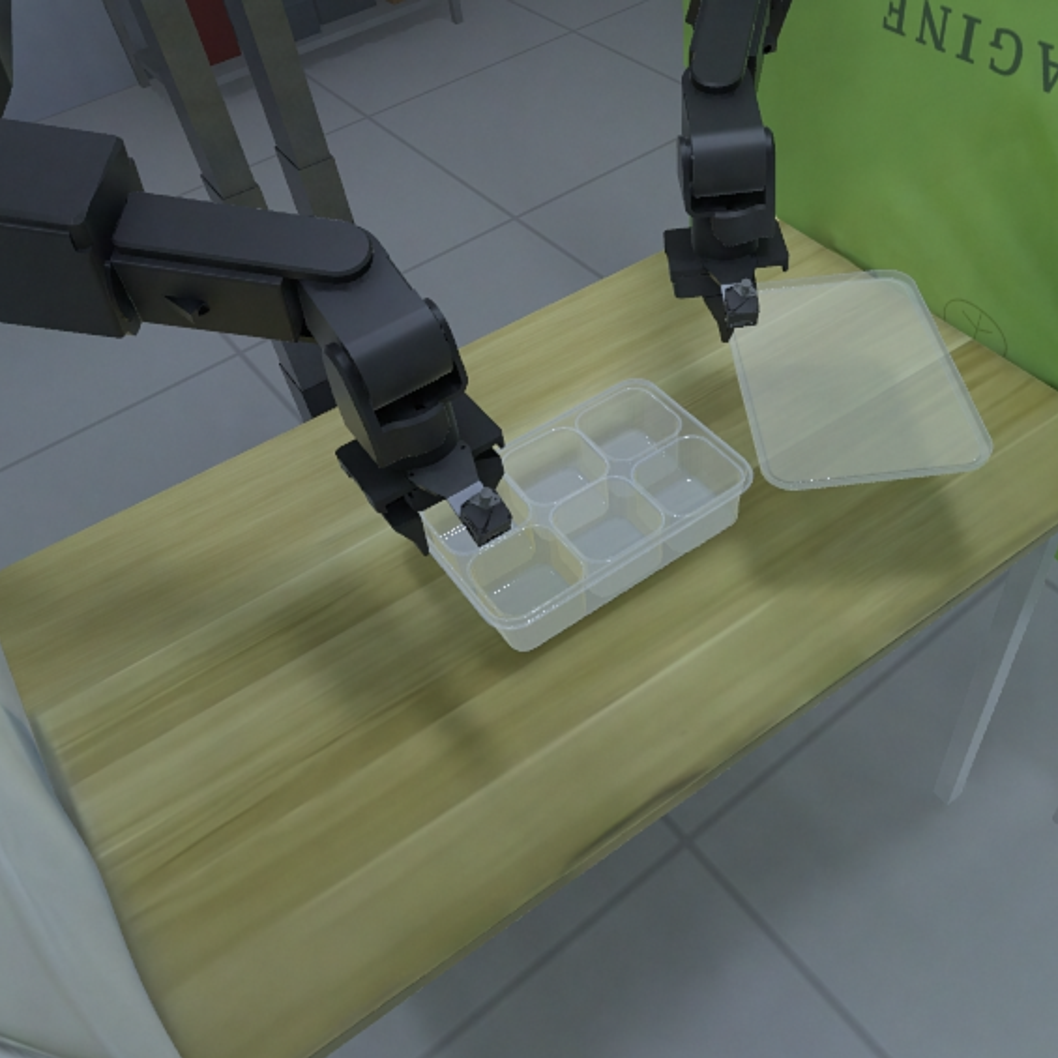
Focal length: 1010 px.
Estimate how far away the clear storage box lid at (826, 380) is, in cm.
91.1
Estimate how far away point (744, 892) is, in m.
1.474
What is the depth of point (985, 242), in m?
1.035
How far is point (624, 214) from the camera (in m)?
2.664
